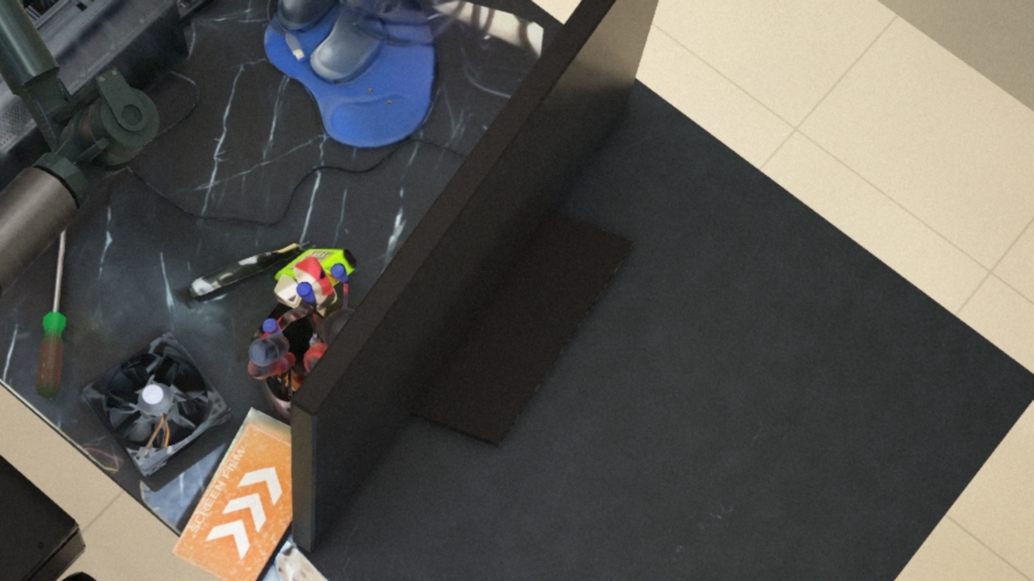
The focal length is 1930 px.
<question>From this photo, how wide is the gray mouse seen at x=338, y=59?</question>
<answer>0.06 m.</answer>
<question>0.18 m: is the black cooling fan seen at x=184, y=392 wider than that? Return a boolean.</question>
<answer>False</answer>
